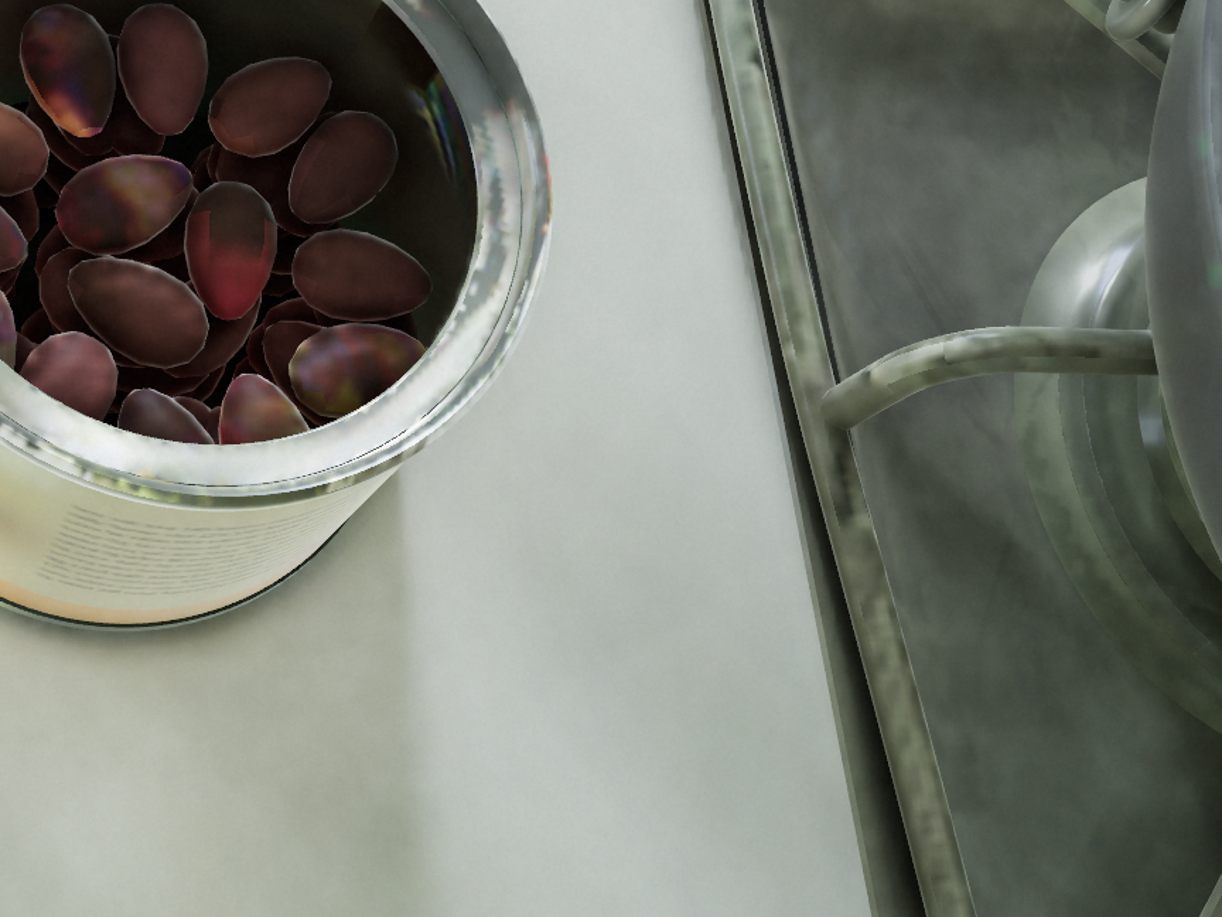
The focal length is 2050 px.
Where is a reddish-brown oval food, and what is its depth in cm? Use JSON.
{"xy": [164, 336], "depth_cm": 25.6}
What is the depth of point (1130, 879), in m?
0.32
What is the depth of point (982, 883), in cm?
31.2
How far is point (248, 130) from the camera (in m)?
0.27
